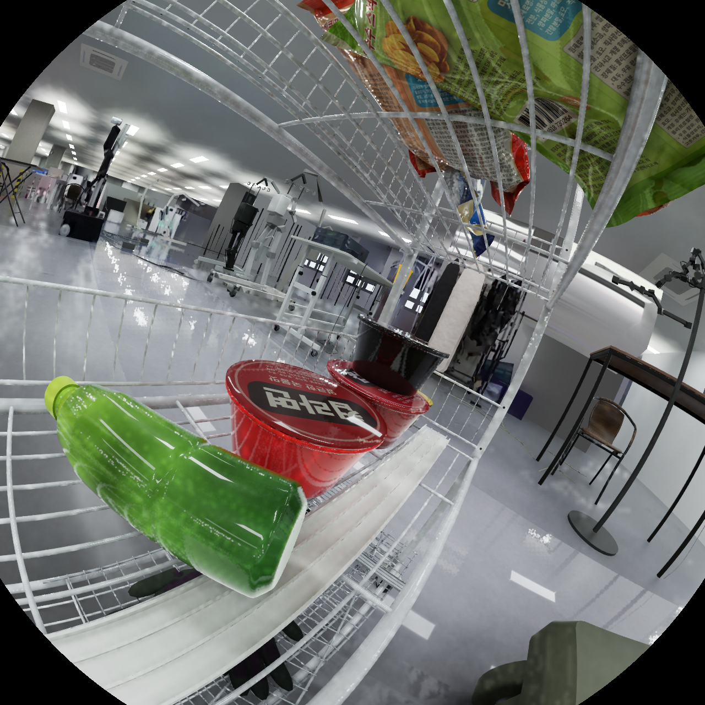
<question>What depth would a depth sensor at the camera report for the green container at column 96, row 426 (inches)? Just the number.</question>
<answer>3.7</answer>
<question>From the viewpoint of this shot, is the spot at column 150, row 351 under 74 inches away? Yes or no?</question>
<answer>yes</answer>
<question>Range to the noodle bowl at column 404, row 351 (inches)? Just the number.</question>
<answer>12.0</answer>
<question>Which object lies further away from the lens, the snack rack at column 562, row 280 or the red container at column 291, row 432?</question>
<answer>snack rack</answer>
